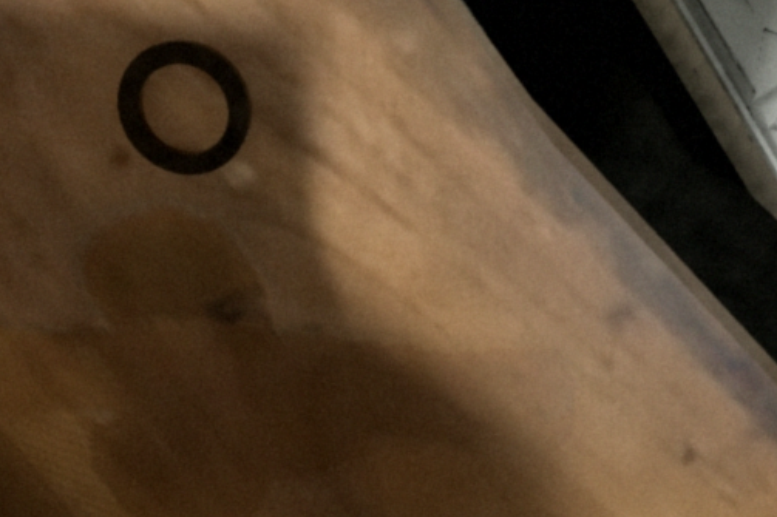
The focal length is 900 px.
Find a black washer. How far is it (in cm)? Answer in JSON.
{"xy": [196, 165], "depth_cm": 13.6}
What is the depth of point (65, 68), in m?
0.13
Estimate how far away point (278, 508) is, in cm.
16.5
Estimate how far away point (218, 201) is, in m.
0.14
